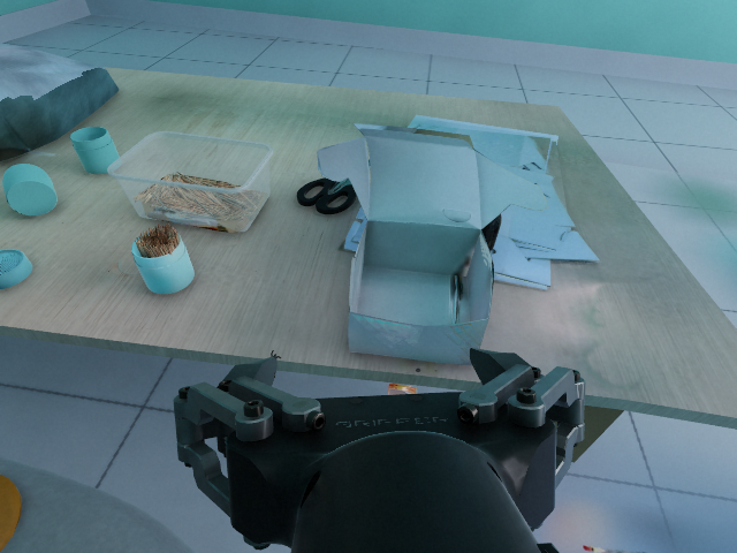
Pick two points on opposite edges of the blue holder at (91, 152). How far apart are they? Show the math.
Real size ~ 5.2 cm
Edge pixels: (79, 157), (112, 140)
Size in pixels = sqrt((112 - 79)**2 + (157 - 140)**2) = 37 px
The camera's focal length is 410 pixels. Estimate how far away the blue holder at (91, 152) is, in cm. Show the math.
Distance from the camera = focal length * real size / size in pixels = 410 * 5.2 / 37 = 57.6 cm
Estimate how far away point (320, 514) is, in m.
0.074
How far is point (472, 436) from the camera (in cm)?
11.1
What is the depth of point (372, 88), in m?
1.705
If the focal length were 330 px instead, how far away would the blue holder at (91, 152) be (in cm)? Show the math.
Distance from the camera = focal length * real size / size in pixels = 330 * 5.2 / 37 = 46.4 cm
